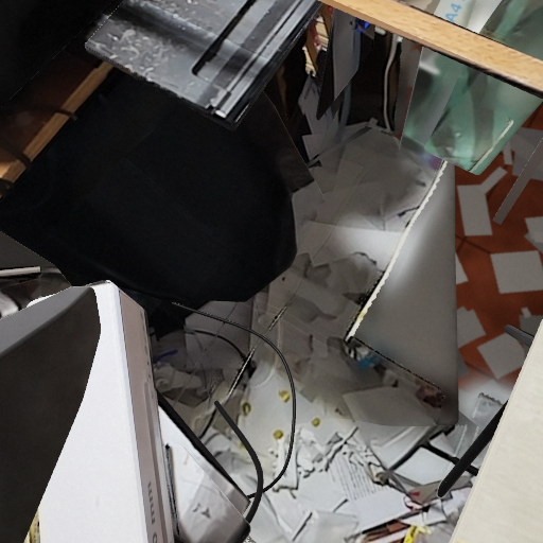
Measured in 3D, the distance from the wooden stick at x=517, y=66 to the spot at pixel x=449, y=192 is 35.1 in.
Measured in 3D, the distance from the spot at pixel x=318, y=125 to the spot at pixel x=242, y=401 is 27.8 in.
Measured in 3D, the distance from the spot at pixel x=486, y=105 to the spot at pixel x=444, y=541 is 28.7 in.
